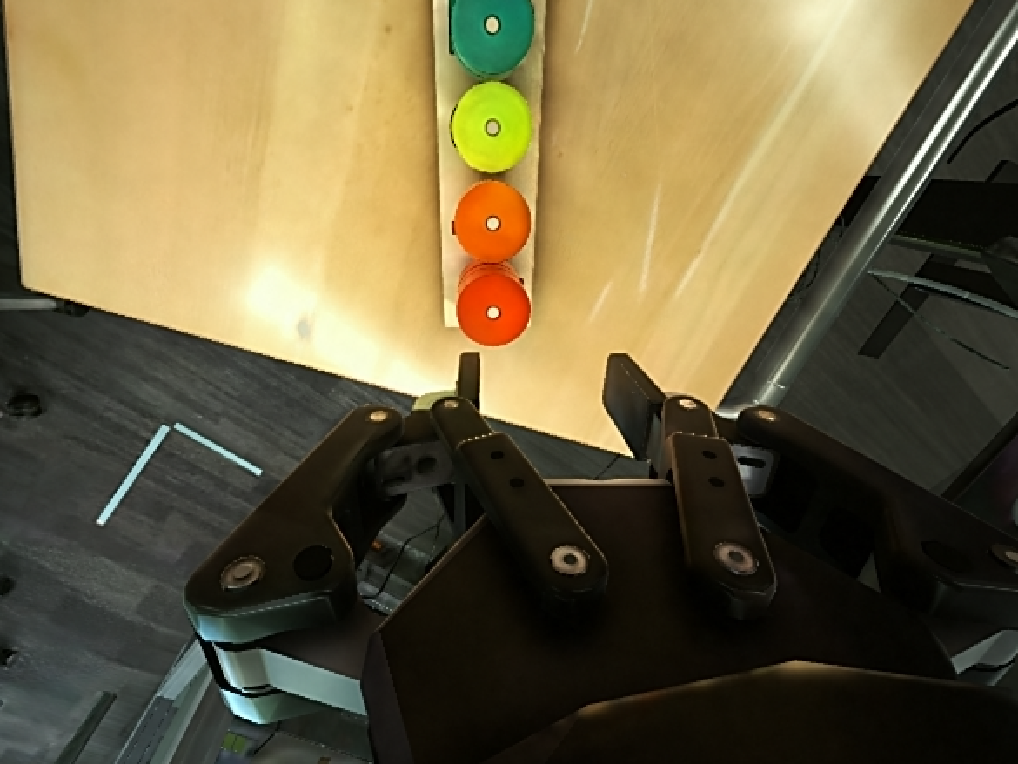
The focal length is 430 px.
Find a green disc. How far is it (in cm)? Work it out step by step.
Pixel: (512, 40)
Edges: (450, 25), (533, 25)
Size in the image = 533 - 450 = 83 px
Actual size ≈ 3.7 cm
Distance from the camera = focal length · actual size / size in the image = 430 · 3.7 / 83 = 19.2 cm
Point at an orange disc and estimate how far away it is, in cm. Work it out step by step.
Pixel: (510, 201)
Edges: (492, 181), (492, 262)
Size in the image = 262 - 181 = 81 px
Actual size ≈ 3.6 cm
Distance from the camera = focal length · actual size / size in the image = 430 · 3.6 / 81 = 19.1 cm
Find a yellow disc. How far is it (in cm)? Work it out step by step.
Pixel: (514, 136)
Edges: (452, 127), (532, 127)
Size in the image = 532 - 452 = 80 px
Actual size ≈ 3.6 cm
Distance from the camera = focal length · actual size / size in the image = 430 · 3.6 / 80 = 19.4 cm
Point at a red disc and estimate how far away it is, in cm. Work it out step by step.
Pixel: (515, 314)
Edges: (493, 269), (493, 345)
Size in the image = 345 - 269 = 76 px
Actual size ≈ 3.8 cm
Distance from the camera = focal length · actual size / size in the image = 430 · 3.8 / 76 = 21.5 cm
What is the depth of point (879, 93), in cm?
23.8
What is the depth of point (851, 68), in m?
0.233
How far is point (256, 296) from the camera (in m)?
0.264
